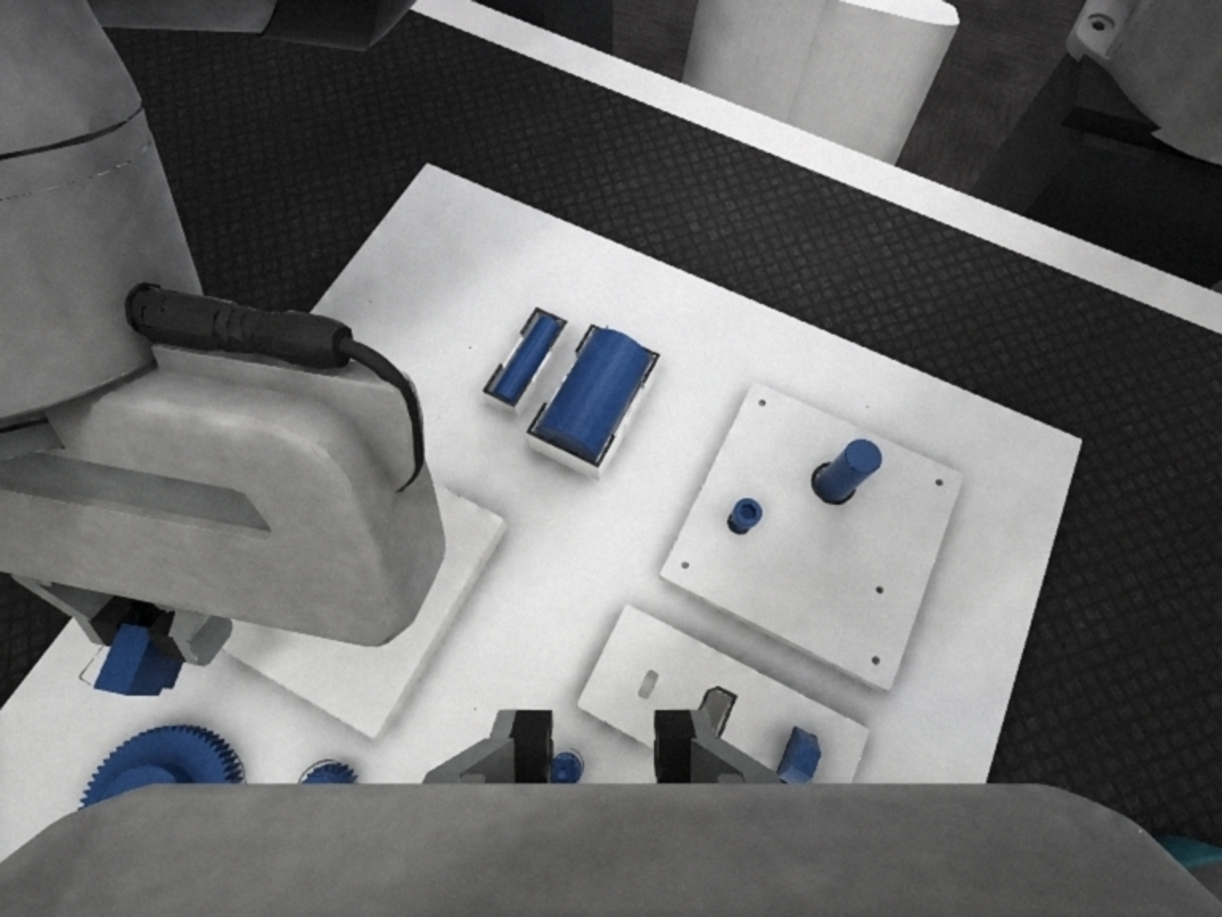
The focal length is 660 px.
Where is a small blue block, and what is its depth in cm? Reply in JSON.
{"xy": [805, 745], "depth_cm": 25.5}
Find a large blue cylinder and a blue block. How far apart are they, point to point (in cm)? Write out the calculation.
Large blue cylinder: pixel (599, 401), depth ≈ 29.9 cm
Blue block: pixel (136, 669), depth ≈ 21.0 cm
Gap across the image ≈ 17.4 cm
Depth gap = 29.9 - 21.0 = 8.9 cm
Total distance = √(gap across the image² + depth gap²) = √(17.4² + 8.9²) = 19.5 cm
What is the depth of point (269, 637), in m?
0.278
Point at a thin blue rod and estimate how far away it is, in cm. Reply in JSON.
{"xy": [522, 368], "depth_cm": 32.4}
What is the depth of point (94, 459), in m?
0.149
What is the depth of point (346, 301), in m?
0.352
